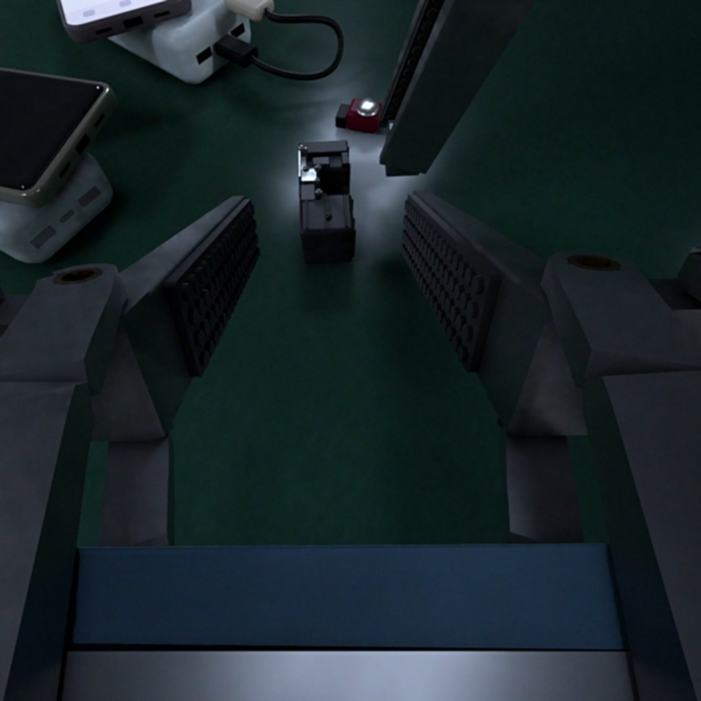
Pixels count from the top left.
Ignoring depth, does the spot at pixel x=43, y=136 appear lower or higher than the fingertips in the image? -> higher
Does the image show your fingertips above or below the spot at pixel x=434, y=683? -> above
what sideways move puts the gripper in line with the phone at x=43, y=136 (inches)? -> 5.5 in to the left
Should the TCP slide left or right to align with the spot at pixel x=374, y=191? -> right
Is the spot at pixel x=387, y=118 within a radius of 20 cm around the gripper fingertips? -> yep
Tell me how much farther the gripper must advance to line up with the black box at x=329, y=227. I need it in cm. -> 4.3 cm
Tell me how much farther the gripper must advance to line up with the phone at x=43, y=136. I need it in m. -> 0.075 m
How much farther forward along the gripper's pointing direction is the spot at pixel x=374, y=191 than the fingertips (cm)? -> 9.7 cm
